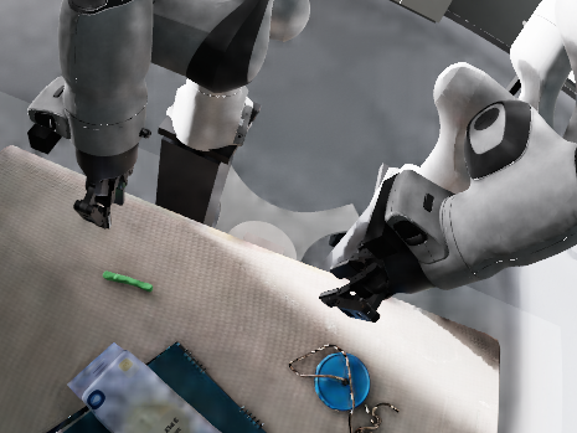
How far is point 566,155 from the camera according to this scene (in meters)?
0.278

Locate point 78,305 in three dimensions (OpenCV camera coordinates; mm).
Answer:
(-340, 149, 599)

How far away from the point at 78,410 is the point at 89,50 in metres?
0.510

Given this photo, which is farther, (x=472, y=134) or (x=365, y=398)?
(x=365, y=398)

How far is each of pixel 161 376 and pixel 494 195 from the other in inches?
20.27

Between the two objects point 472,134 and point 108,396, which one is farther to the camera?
point 108,396

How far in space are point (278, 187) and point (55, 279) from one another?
1.318m

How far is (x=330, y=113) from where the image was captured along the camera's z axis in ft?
7.470

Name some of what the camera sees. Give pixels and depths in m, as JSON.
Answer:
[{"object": "blue round disc", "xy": [339, 390], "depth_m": 0.658}, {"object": "tissue pack", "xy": [132, 402], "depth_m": 0.440}]

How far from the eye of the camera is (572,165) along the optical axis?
27.0cm

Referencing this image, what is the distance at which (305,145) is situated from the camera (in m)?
2.064

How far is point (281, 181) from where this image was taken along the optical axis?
188.1cm

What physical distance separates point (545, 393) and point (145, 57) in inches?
89.00

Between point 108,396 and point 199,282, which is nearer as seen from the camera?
point 108,396

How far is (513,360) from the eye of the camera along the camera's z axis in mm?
1747

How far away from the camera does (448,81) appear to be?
24.69 inches

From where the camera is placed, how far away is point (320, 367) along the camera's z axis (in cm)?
66.9

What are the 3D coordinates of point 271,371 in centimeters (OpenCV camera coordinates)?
(-2.5, 25.8, 64.9)
